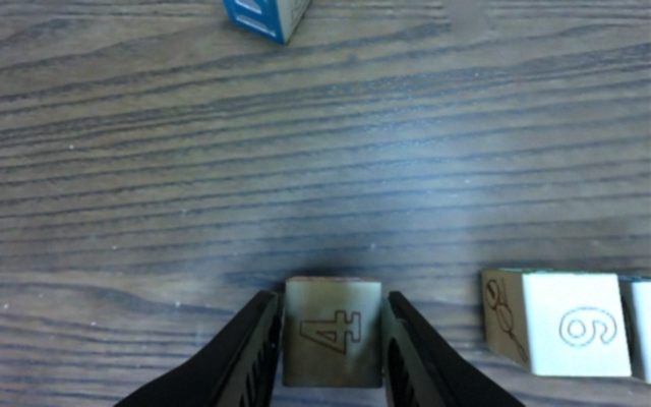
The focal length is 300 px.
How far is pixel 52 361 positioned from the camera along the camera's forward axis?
12.1 cm

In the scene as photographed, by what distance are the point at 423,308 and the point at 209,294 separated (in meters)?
0.088

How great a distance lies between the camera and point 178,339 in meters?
0.122

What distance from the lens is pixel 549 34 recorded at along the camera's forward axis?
14.3 cm

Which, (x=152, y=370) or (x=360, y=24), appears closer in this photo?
(x=152, y=370)

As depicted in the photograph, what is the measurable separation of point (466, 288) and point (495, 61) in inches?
4.11

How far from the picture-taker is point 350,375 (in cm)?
8.8

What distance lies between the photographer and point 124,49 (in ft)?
0.471

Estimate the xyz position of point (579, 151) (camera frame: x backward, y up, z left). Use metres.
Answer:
(-0.134, 0.023, -0.112)

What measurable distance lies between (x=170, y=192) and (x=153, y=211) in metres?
0.011

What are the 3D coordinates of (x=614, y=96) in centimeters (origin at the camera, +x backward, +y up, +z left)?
(-13.8, 4.9, -13.1)

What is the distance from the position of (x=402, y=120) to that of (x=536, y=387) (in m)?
0.120

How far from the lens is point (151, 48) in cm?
14.4

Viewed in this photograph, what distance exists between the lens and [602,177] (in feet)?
0.432

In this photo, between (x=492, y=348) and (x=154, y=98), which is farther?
(x=154, y=98)

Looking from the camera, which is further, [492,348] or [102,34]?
[102,34]

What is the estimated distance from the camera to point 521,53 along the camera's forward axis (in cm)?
14.2
